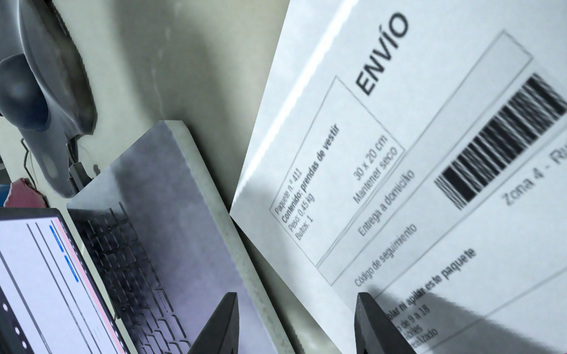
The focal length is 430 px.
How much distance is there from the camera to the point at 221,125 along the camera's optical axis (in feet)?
0.65

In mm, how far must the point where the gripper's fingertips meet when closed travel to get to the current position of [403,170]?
51

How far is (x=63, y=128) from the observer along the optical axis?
352 mm

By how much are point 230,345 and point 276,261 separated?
0.08 m

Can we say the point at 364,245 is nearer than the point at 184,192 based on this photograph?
Yes

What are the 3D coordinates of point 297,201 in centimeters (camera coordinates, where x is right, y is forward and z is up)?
(0.5, 16.4, -0.9)

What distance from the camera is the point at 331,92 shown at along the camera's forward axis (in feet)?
0.44

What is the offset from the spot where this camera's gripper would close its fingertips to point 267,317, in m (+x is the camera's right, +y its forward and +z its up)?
(-0.012, 0.088, -0.032)

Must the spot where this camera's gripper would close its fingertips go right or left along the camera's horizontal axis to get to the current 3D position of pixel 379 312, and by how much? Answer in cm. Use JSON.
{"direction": "right", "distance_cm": 2.0}

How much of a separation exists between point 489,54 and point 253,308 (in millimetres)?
162

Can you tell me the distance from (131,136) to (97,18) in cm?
7.2

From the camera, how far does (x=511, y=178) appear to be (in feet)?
0.34

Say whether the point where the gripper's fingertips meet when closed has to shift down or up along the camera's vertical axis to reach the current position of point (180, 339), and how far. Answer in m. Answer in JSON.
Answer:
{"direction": "down", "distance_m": 0.075}

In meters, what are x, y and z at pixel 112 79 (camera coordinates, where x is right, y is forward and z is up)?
(-0.107, 0.265, 0.061)

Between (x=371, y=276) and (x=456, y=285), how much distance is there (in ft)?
0.10

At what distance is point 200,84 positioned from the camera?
7.84 inches

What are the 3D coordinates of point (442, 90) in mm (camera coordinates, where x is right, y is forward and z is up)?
(40, 108, 22)

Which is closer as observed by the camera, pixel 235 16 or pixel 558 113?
pixel 558 113

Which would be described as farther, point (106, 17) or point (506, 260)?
point (106, 17)

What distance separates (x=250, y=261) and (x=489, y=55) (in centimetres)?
15.3

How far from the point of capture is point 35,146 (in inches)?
16.94

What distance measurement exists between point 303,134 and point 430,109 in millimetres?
49

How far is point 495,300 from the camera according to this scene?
0.12m

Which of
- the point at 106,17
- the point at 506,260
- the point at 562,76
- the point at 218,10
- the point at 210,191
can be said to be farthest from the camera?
the point at 106,17

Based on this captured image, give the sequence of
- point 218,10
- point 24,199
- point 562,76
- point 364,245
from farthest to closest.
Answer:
1. point 24,199
2. point 218,10
3. point 364,245
4. point 562,76

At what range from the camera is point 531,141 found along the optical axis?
0.10 meters

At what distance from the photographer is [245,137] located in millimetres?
189
